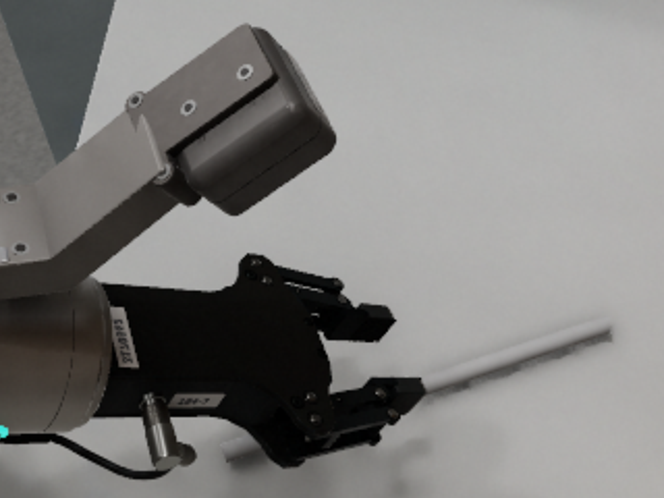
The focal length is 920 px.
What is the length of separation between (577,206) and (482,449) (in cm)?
16.8

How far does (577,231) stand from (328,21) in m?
0.238

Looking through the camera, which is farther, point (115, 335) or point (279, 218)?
point (279, 218)

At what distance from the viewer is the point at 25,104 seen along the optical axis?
1.649 m

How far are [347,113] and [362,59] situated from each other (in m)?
0.053

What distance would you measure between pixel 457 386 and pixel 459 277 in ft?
0.224

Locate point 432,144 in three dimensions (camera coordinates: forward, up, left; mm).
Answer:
(570, 66, -63)

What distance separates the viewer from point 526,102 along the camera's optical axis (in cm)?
59.1

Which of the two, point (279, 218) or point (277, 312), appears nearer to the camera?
point (277, 312)

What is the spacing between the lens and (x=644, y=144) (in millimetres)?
568

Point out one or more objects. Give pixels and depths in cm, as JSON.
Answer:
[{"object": "white straw", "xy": [526, 349], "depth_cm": 47.0}]

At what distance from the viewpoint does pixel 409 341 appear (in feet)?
1.593

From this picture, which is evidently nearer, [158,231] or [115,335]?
[115,335]

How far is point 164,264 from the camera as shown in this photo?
51.8 cm

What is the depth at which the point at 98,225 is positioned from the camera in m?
0.271

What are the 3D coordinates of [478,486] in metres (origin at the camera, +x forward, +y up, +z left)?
(0.438, -0.112, -0.069)

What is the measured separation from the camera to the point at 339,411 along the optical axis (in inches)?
15.02

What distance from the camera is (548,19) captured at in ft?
2.104
